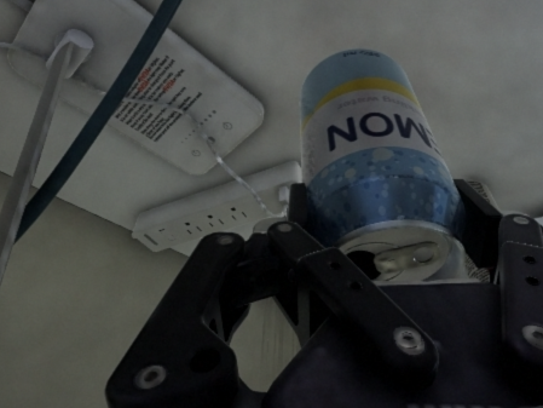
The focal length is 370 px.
- With 3 inches more along my pointing direction, would I still be short of the dark blue power cable at <50, 193>? (Y/N)
- N
- Looking at the image, is the dark blue power cable at <50, 193> situated on the gripper's left or right?
- left
